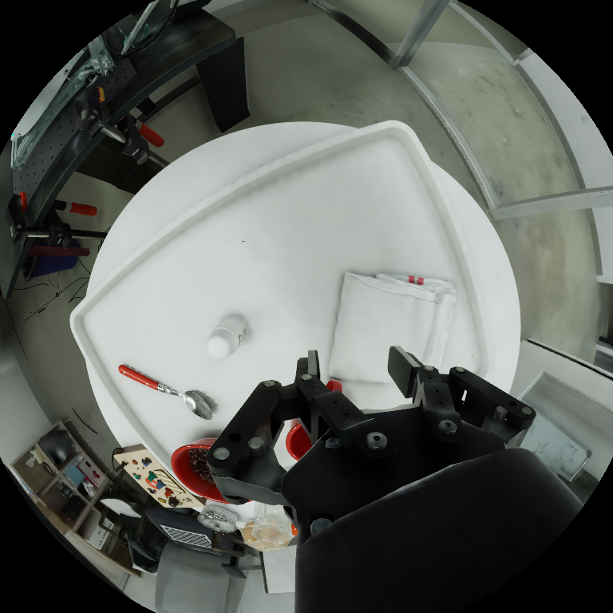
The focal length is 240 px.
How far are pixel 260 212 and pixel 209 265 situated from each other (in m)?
0.096

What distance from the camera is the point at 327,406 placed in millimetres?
84

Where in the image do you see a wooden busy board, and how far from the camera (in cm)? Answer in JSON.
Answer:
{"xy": [150, 478], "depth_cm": 32.3}

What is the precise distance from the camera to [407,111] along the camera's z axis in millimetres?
886

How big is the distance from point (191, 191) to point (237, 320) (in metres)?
0.194

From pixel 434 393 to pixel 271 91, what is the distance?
55.14 inches

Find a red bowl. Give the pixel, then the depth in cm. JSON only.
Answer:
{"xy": [177, 460], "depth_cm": 29.7}

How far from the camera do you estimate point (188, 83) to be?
0.743m

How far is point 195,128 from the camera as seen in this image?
0.872m

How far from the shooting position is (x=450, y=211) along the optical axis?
264 mm

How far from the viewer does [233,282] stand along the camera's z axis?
29.7 centimetres

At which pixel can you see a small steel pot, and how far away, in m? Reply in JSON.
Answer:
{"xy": [213, 508], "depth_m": 0.376}

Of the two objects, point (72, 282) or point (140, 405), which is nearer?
point (140, 405)

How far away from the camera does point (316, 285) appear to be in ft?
0.989

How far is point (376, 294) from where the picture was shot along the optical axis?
0.974ft

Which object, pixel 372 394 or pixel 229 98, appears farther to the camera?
pixel 229 98

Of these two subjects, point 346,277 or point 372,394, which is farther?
point 372,394

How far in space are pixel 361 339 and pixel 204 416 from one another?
0.863 feet

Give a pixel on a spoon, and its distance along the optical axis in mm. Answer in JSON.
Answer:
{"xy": [190, 401], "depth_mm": 325}

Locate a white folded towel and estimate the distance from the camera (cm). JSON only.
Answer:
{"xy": [366, 299], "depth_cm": 29.8}

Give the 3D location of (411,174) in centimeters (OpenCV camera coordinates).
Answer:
(15.0, -18.9, 27.8)

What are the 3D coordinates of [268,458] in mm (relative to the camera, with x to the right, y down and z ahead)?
(-13, 53, 70)

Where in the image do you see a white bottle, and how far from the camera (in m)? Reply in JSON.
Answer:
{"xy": [226, 332], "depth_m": 0.251}
